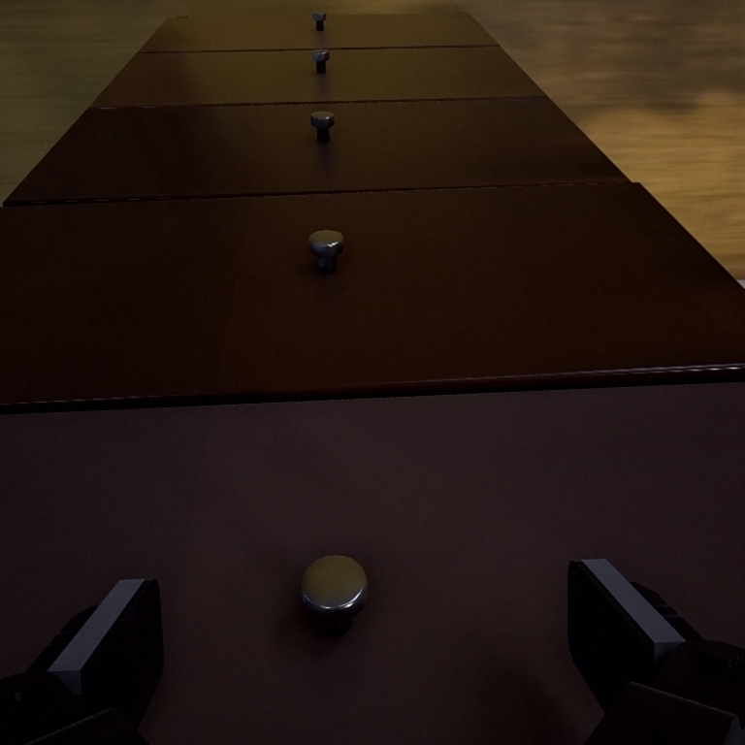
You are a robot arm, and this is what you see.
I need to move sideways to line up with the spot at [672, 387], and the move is 11.1cm to the right.
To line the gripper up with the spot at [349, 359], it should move 0.3cm to the left and 4.2cm up.
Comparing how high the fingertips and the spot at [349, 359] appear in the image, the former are lower.
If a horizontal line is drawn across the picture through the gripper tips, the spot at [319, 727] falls below it.
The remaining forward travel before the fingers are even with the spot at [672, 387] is 9.4cm.
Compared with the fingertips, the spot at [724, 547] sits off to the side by 9.8cm to the right.
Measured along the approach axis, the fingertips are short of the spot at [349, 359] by 11.0cm.
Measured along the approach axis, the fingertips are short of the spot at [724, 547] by 3.4cm.
